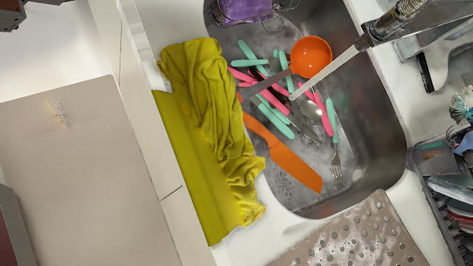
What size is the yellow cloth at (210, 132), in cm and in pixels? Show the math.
Actual span ≈ 33.0 cm
Edges: (177, 42), (245, 226)
Span in the image = √((245 - 177)² + (226 - 42)²) = 196 px
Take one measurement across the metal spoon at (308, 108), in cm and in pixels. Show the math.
Actual span ≈ 6.4 cm
Edges: (297, 103), (322, 115)
Span in the image = √((322 - 297)² + (115 - 103)²) = 28 px
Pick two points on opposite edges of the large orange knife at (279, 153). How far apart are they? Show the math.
Actual span ≈ 4.5 cm
Edges: (273, 161), (286, 146)
Span in the image = √((286 - 273)² + (161 - 146)²) = 20 px
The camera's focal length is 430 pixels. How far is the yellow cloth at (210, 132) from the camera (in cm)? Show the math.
Distance = focal length × actual span / span in the image = 430 × 33.0 / 196 = 72.4 cm
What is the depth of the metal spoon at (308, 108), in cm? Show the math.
Distance = focal length × actual span / span in the image = 430 × 6.4 / 28 = 98.3 cm
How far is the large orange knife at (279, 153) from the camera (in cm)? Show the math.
Distance = focal length × actual span / span in the image = 430 × 4.5 / 20 = 96.8 cm
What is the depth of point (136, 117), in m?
1.304
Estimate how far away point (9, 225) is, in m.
1.156
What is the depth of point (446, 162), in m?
0.720
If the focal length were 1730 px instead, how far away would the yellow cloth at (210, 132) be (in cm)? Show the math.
Distance = focal length × actual span / span in the image = 1730 × 33.0 / 196 = 291.3 cm
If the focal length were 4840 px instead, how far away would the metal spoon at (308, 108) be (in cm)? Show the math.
Distance = focal length × actual span / span in the image = 4840 × 6.4 / 28 = 1106.3 cm
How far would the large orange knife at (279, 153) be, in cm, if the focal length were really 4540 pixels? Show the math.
Distance = focal length × actual span / span in the image = 4540 × 4.5 / 20 = 1021.5 cm
